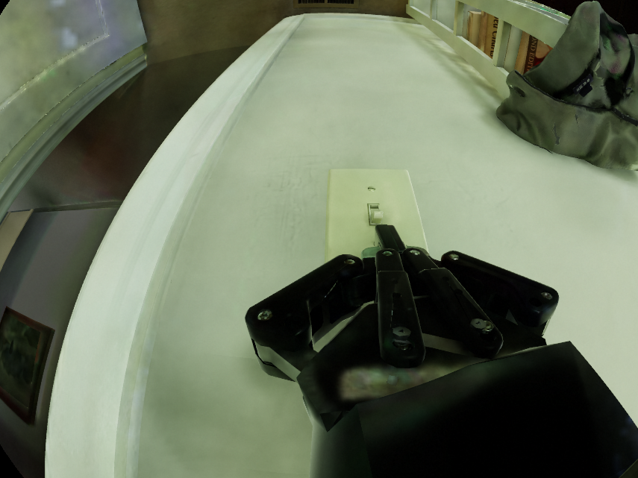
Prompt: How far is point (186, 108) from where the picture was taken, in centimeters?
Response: 131.2 centimeters

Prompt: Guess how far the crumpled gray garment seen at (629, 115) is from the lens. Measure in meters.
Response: 0.182 meters

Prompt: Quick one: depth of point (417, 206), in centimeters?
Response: 22.5 centimeters

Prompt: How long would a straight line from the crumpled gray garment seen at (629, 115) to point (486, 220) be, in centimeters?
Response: 34.0 centimeters

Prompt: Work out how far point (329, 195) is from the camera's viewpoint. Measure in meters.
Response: 0.236 meters

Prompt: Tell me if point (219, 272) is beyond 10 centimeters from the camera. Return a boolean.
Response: True

